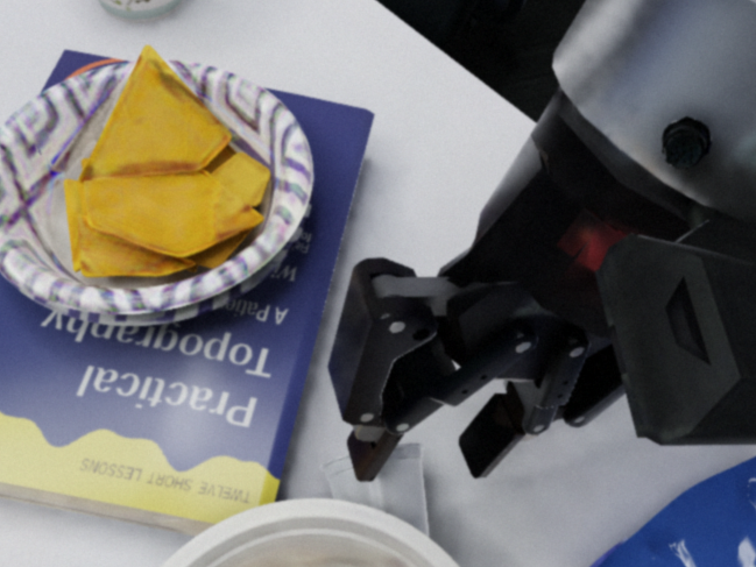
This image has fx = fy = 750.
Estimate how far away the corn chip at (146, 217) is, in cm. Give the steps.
Real size ≈ 7.4 cm
Opposite edges: (88, 223), (252, 207)
Size in pixels = √((252 − 88)² + (223 − 207)²) = 165 px
Distance from the camera = focal length × real size ÷ size in pixels = 750 × 7.4 ÷ 165 = 33.6 cm
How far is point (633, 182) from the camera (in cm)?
20.6
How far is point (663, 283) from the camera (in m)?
0.153
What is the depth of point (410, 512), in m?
0.329
